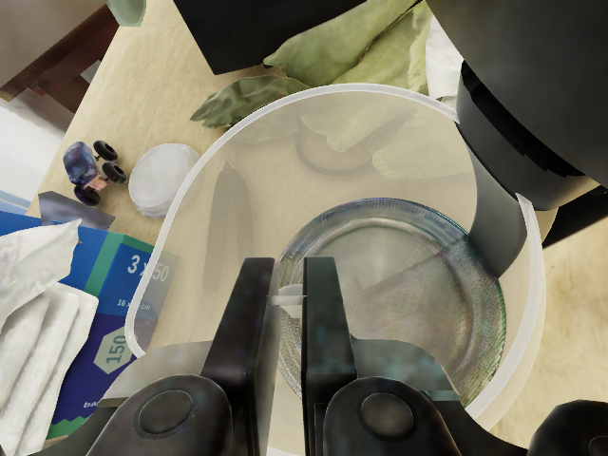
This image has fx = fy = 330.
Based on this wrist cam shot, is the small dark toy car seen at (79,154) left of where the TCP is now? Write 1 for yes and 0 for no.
1
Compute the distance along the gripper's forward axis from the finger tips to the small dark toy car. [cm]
~29.6 cm
